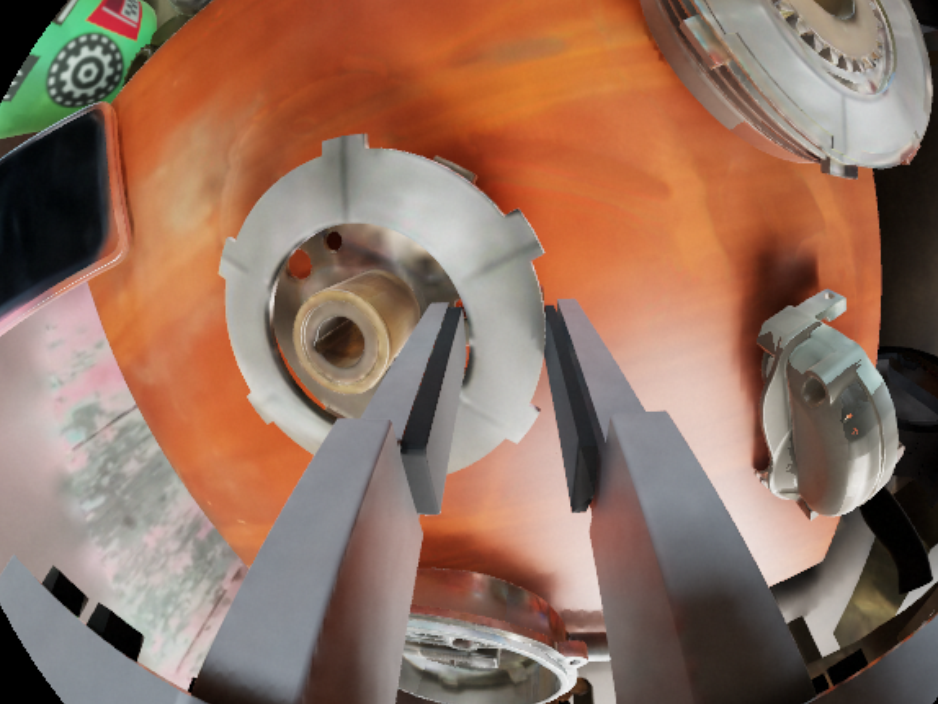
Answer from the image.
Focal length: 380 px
Question: find the forward offset of the black smartphone from the fingertips along the gripper's axis
Report lengths in centimetres. Format: JSON
Answer: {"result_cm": 2.2}

Question: left or right of the gripper, the black smartphone? Format: JSON
Answer: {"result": "left"}

Question: in gripper-cam coordinates, is the black smartphone an up move or a down move? Format: JSON
Answer: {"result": "up"}

